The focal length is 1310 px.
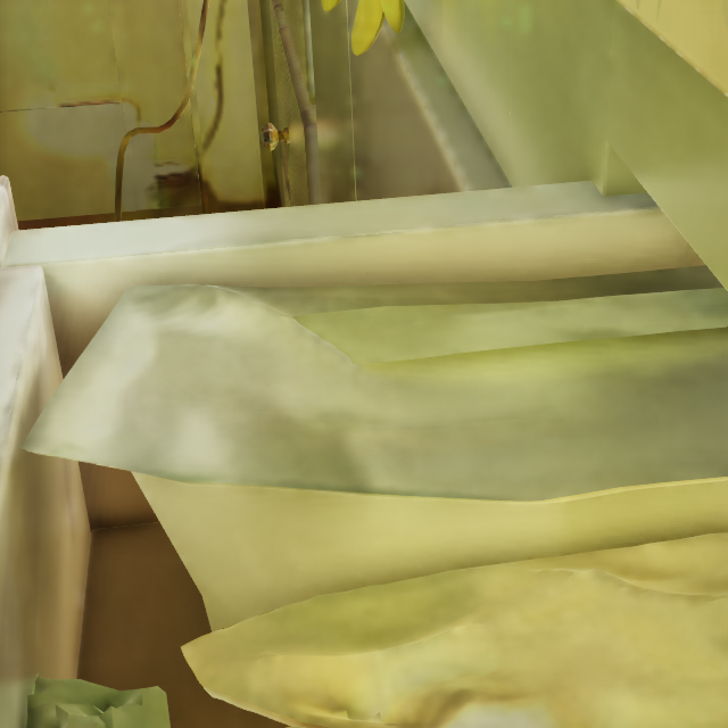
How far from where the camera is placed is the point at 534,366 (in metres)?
0.278

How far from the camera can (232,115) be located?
7.349 ft

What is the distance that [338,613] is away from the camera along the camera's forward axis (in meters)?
0.235

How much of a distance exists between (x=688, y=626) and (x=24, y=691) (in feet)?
0.384

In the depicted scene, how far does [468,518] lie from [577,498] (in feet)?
0.067

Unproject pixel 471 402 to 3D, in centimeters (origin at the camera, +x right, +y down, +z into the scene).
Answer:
(2.2, 0.8, 26.6)

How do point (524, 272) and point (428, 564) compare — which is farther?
point (524, 272)

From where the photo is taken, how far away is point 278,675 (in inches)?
8.54

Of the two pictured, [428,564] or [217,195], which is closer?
[428,564]

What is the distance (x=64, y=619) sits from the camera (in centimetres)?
28.6

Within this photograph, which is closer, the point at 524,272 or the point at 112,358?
the point at 112,358

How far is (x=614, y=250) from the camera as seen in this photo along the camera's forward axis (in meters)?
0.321

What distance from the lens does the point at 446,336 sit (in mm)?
277

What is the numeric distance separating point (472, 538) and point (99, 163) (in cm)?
216.3

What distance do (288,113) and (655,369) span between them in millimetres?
1182

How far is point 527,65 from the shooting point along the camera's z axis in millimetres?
390

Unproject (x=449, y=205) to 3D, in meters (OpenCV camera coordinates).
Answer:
(0.021, -0.039, 0.322)
